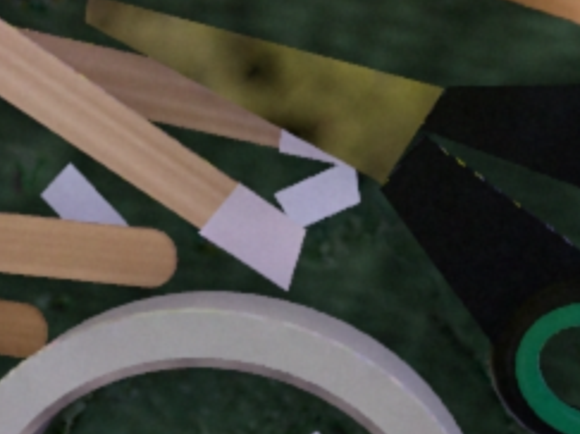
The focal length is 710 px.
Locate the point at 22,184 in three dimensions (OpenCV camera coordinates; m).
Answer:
(-0.042, -0.005, 0.127)

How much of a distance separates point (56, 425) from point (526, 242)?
0.292ft

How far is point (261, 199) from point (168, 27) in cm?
2.9

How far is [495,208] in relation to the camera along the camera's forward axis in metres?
0.108

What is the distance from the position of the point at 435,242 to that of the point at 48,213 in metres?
0.064

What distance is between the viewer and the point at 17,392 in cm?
12.3

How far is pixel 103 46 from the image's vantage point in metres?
0.121

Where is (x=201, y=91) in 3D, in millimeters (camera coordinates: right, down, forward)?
(-13, -19, 118)

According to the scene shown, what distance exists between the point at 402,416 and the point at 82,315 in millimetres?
58

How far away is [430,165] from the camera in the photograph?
0.109m

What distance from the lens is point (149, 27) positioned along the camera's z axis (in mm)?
116

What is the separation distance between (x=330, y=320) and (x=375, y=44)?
1.80 inches

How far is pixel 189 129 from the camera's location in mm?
121

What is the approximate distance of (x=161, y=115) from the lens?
4.72 inches

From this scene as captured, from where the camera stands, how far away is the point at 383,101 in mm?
111

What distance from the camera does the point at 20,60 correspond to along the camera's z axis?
118 millimetres

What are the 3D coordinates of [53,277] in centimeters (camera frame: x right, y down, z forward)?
(-3.9, 1.1, 12.9)

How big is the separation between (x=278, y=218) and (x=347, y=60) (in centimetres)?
2.8
